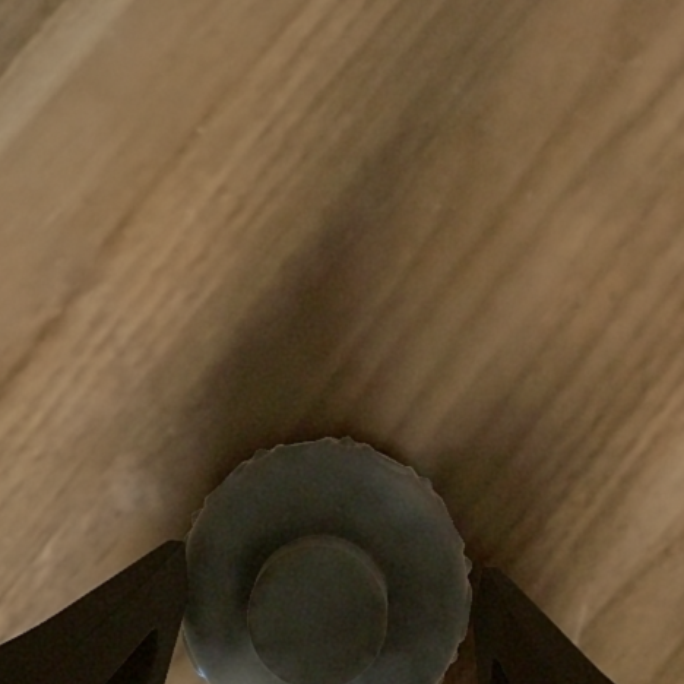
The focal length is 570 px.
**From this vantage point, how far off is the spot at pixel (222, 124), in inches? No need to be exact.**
5 inches.

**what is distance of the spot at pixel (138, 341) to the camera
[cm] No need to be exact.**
13 centimetres.

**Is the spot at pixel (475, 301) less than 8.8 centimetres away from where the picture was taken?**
No.

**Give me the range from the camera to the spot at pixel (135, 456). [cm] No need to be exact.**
13 centimetres.

